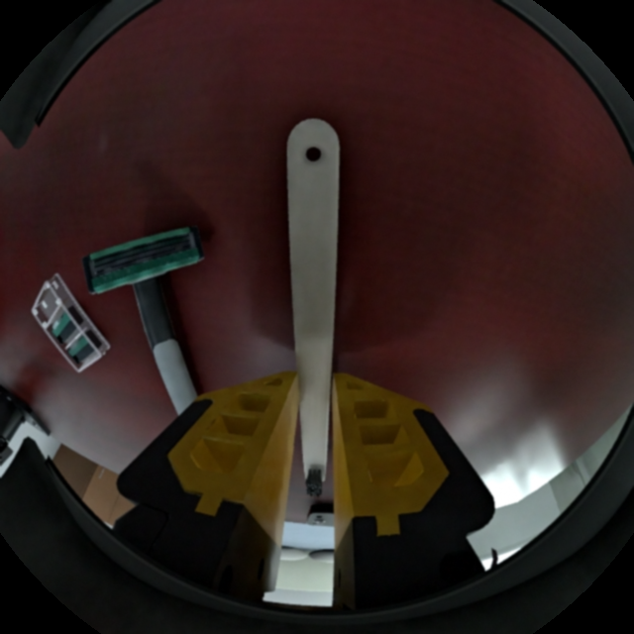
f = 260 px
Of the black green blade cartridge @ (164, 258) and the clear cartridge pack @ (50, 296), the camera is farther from the clear cartridge pack.
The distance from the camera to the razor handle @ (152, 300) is 8.2cm.
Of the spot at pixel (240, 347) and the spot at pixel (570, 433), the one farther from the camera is the spot at pixel (570, 433).
